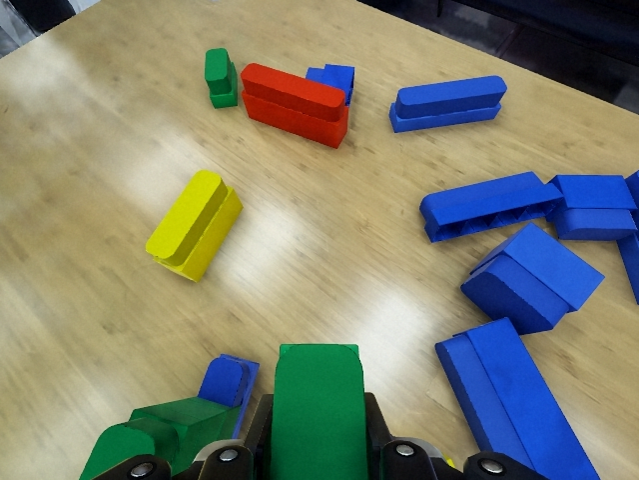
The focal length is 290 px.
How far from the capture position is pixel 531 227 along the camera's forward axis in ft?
0.78

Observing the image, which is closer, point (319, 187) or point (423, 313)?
point (423, 313)

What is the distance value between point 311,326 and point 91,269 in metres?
0.24

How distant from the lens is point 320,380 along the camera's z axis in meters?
0.09

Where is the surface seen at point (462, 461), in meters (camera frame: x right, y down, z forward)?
(0.112, 0.172, 0.228)

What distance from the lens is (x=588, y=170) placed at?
0.33 metres

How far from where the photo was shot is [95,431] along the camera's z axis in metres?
0.25

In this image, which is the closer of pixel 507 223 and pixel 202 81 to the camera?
pixel 507 223

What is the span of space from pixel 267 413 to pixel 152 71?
0.50 meters

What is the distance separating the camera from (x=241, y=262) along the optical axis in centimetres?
30.2

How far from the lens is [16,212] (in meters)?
0.34

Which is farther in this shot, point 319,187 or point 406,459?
point 319,187

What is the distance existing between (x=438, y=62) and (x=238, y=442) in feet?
1.60

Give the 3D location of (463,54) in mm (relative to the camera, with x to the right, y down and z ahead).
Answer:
(205, -263, 416)

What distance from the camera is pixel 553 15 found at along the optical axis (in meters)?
0.45

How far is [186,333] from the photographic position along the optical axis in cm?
27.5

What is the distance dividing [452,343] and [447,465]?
179 millimetres

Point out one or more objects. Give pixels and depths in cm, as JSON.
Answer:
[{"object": "green block", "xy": [305, 378], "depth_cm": 9.1}, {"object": "red block", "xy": [282, 100], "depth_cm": 32.9}, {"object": "long blue block", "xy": [496, 203], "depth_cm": 28.1}, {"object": "yellow block", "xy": [182, 250], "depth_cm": 25.4}]
